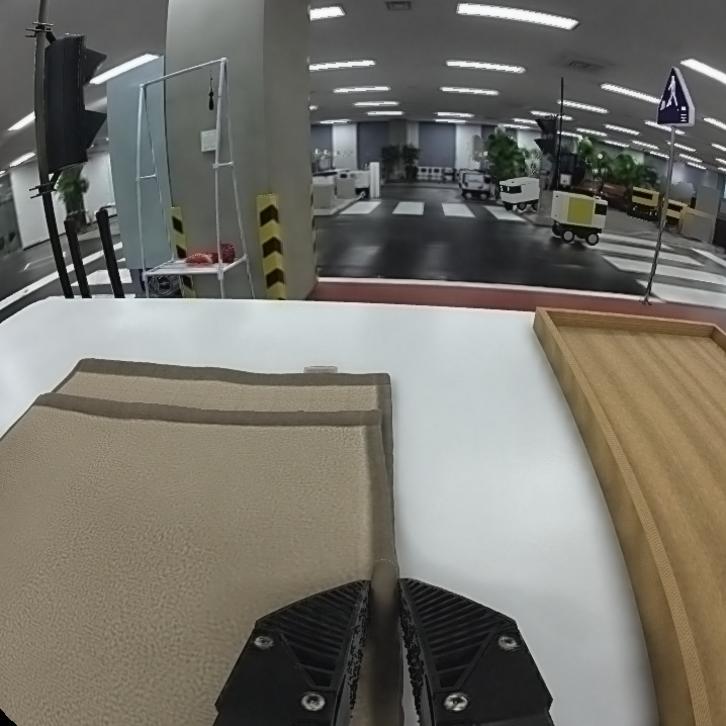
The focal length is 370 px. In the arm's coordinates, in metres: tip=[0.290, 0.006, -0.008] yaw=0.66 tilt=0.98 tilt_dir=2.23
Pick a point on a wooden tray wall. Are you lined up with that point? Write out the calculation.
Wooden tray wall: pixel (612, 460)
Spot straight below the gripper: (385, 615)
Error right in the image ≈ 0.131 m
Error up in the image ≈ 0.068 m
Image right, in the arm's axes = (cos(yaw), sin(yaw)) = (cos(0.66), sin(0.66)) = (0.790, 0.613)
Image up, in the arm's axes = (-sin(yaw), cos(yaw)) = (-0.613, 0.790)
Move = error right × image right + error up × image up = 0.131 × (0.790, 0.613) + 0.068 × (-0.613, 0.790) = (0.062, 0.134) m
Goal = tip + move = (0.290, 0.006) + (0.062, 0.134) = (0.352, 0.140) m
Length of the move = √(0.062² + 0.134²) = 0.148 m
Lined up (within 0.02 m)? 0.148 ≥ 0.02, so no
